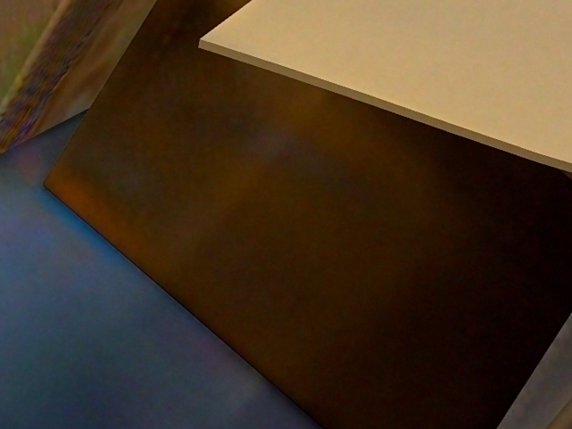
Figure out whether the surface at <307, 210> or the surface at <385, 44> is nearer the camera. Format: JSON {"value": "surface at <385, 44>"}
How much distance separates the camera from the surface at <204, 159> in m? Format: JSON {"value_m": 1.85}
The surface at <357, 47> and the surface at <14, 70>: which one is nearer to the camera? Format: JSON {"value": "surface at <357, 47>"}
